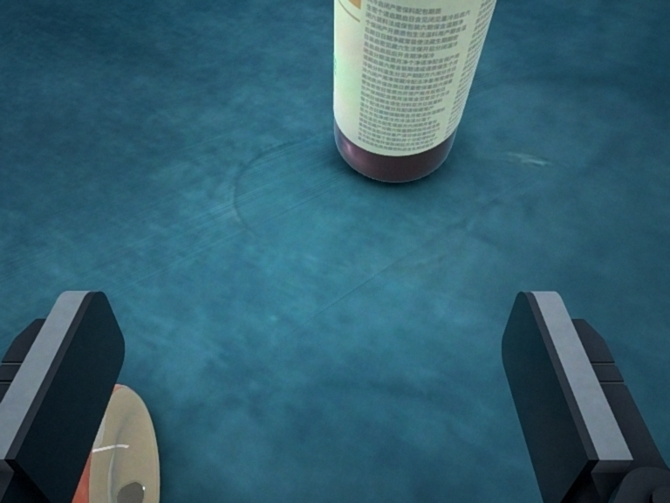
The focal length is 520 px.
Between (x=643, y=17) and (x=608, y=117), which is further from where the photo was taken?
(x=643, y=17)

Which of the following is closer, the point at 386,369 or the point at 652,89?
the point at 386,369

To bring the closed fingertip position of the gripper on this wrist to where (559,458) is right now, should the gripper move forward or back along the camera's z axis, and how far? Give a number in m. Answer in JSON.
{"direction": "back", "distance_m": 0.029}

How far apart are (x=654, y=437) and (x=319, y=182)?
0.631 ft

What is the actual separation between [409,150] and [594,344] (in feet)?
0.552

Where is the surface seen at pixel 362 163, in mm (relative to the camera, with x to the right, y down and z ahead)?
(14, -46, 270)

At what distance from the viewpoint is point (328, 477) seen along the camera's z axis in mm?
208

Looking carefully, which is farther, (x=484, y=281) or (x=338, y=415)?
(x=484, y=281)

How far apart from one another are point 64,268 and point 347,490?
0.169m

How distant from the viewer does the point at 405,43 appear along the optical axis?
0.199 m

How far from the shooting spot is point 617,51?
0.333 meters

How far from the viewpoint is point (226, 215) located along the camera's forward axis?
0.270 m

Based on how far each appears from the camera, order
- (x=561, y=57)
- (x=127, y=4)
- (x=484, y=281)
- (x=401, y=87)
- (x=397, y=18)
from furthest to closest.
1. (x=127, y=4)
2. (x=561, y=57)
3. (x=484, y=281)
4. (x=401, y=87)
5. (x=397, y=18)

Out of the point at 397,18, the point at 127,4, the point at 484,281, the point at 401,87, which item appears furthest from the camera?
the point at 127,4

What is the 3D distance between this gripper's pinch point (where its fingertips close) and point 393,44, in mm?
126

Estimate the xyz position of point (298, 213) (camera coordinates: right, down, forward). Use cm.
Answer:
(-1.9, -2.0, 27.0)

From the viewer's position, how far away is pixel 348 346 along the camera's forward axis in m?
0.235

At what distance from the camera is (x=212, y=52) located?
331 millimetres

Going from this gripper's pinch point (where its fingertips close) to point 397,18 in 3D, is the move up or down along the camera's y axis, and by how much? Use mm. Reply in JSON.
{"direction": "up", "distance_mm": 96}

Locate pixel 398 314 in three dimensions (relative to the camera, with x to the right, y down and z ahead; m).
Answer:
(0.029, 0.029, 0.242)

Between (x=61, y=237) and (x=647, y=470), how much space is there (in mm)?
265

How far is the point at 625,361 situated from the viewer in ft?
0.759

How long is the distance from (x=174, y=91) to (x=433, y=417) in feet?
0.776

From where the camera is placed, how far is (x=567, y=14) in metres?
0.351

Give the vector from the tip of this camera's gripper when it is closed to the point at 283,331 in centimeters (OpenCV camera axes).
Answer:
(-1.8, 2.6, 12.1)

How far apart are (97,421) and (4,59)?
316 millimetres

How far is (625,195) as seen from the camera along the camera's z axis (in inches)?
10.88
